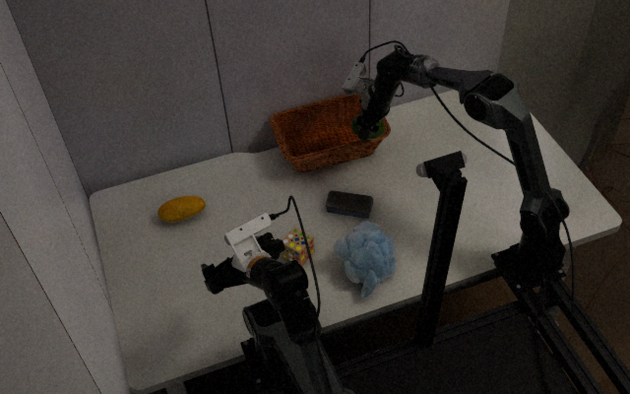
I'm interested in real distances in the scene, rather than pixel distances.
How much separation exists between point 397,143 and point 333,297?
0.52 metres

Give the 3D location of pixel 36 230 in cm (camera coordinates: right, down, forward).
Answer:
(-38.7, 4.7, 102.3)

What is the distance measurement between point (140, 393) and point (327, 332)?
0.41m

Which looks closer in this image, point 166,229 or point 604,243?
point 166,229

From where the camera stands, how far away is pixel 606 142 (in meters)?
2.96

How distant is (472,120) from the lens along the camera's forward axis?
202.1 cm

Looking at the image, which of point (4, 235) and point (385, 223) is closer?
point (4, 235)

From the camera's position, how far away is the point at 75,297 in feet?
3.89

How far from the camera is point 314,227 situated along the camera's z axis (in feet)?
5.88

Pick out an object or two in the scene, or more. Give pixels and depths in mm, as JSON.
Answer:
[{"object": "yellow mango", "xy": [197, 205], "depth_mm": 1802}]

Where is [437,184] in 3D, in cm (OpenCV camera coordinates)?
(21.1, -2.1, 126.3)

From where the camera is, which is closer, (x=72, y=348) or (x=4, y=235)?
(x=4, y=235)

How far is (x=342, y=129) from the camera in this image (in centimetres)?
200.9

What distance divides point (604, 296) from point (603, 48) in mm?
836

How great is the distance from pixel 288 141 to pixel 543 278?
768 millimetres

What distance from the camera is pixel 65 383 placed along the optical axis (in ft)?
2.96

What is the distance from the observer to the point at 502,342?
1.54 m

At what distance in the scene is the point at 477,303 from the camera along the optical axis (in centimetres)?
250.7
